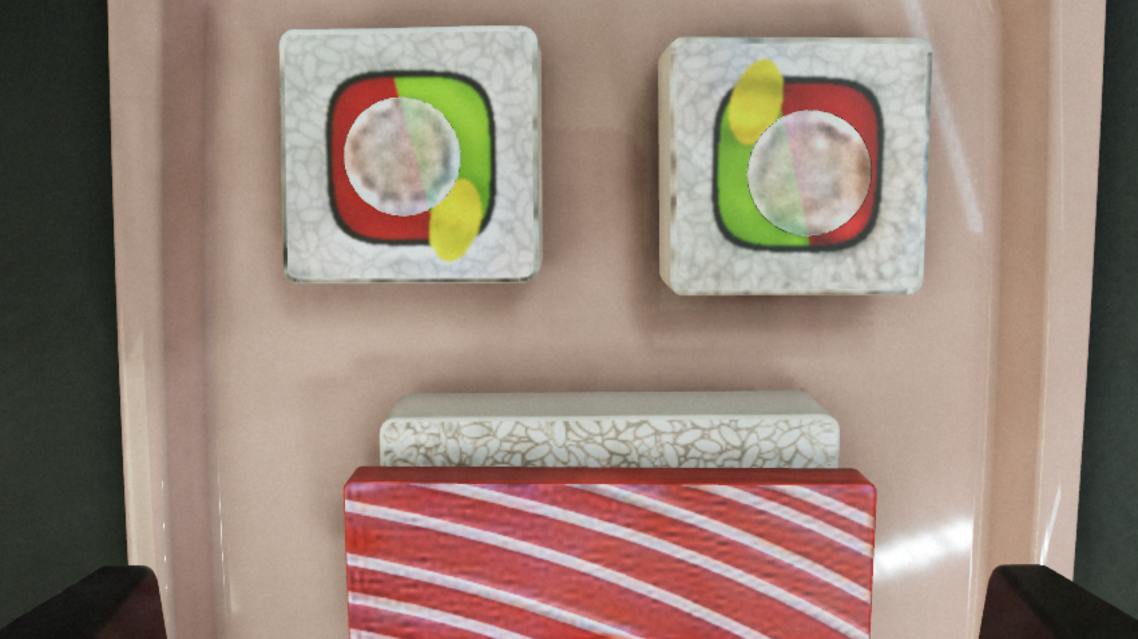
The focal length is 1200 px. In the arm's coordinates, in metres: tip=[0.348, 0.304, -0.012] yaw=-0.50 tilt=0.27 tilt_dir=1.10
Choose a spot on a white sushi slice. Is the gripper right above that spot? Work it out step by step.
White sushi slice: at (395, 174)
Going straight down, the gripper lands at: (570, 430)
Gap right in the picture ≈ -0.025 m
Gap up in the picture ≈ 0.038 m
Picture right, in the arm's axes = (cos(yaw), sin(yaw)) = (cos(-0.50), sin(-0.50)) = (0.878, -0.479)
Picture up, in the arm's axes = (-sin(yaw), cos(yaw)) = (0.479, 0.878)
Move = gap right × picture right + gap up × picture up = -0.025 × (0.878, -0.479) + 0.038 × (0.479, 0.878) = (-0.004, 0.045) m
New position = tip + move = (0.348, 0.304) + (-0.004, 0.045) = (0.344, 0.349) m
Distance to move = √((-0.004)² + 0.045²) = 0.045 m
Lined up (within 0.02 m)? 0.045 ≥ 0.02, so no
